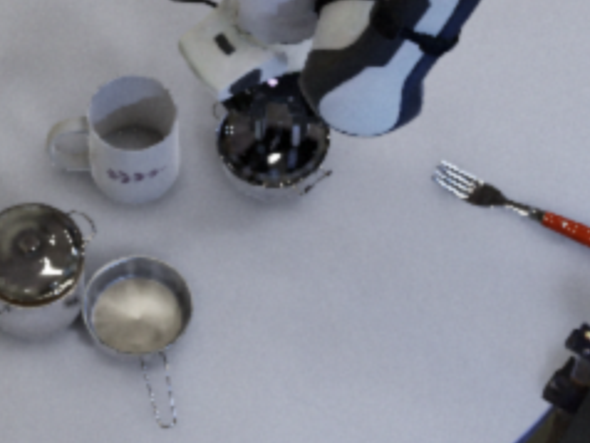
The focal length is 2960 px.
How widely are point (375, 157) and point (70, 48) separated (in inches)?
12.03

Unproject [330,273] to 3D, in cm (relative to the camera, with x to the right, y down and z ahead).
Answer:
(3.2, 4.7, 266.5)

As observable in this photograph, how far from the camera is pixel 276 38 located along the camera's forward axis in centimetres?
244.7

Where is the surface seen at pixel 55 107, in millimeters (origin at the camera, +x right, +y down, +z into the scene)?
(-221, -106, 2738)

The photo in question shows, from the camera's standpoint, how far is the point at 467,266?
2.672 meters

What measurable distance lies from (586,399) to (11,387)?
50.9 cm

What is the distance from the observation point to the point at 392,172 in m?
2.715

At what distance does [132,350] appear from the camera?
2625 mm

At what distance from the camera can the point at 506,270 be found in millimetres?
2671

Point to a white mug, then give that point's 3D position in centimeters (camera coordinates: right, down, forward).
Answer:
[122,139], at (-15.8, -7.5, 271.6)

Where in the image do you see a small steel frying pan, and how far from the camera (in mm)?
(147, 318), 2640 mm

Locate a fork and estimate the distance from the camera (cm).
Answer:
(492, 194), 270.3 cm

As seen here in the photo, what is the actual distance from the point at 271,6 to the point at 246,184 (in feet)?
1.021

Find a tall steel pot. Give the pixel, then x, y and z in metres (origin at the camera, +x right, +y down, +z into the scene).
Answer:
(65, 303), at (-0.200, 0.071, 2.589)

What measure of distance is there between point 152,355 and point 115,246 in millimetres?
123

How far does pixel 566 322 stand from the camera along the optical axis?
264.8 cm

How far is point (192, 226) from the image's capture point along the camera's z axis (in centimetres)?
268.4

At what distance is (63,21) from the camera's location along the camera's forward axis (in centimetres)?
278.1

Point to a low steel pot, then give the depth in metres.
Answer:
[303,184], 2.687 metres
